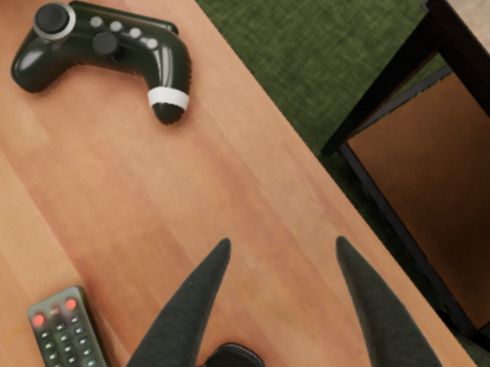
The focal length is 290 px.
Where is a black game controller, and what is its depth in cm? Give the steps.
Position in the image: (47, 54)
Endpoints: (23, 39), (191, 79)
Size in the image = sqrt((191 - 23)^2 + (79 - 39)^2) = 173 px
Real size: about 14.6 cm
Depth = focal length * real size / size in the image = 290 * 14.6 / 173 = 24.5 cm
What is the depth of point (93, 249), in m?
0.262
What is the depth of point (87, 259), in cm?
26.1
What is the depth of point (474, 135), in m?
0.616
